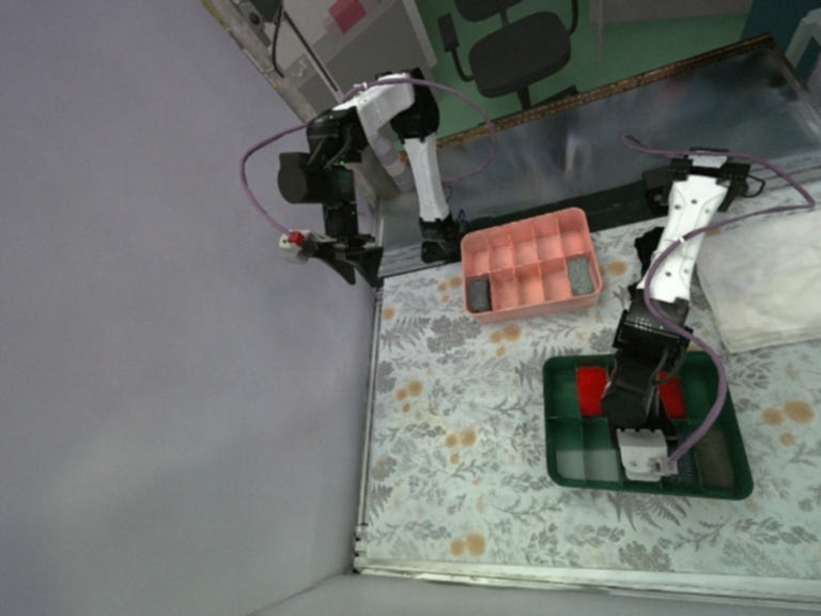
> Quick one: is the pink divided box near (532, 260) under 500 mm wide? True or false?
True.
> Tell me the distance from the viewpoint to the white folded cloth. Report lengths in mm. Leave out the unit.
685
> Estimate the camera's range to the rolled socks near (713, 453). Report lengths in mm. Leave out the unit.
579
